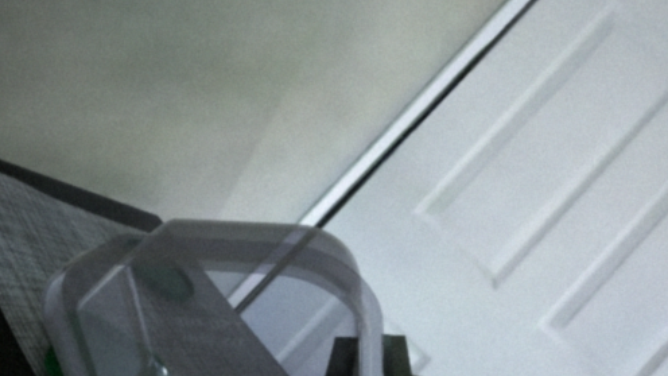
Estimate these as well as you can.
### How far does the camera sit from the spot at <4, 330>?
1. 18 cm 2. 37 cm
2

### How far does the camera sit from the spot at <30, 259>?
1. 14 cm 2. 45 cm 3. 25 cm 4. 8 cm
2

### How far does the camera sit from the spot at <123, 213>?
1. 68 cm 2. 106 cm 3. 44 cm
1

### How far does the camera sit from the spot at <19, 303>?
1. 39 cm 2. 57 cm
1

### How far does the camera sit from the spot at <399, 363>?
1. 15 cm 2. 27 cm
1

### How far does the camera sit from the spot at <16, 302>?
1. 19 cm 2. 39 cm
2

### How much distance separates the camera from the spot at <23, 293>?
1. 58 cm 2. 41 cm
2

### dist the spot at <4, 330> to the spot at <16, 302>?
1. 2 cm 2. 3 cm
2

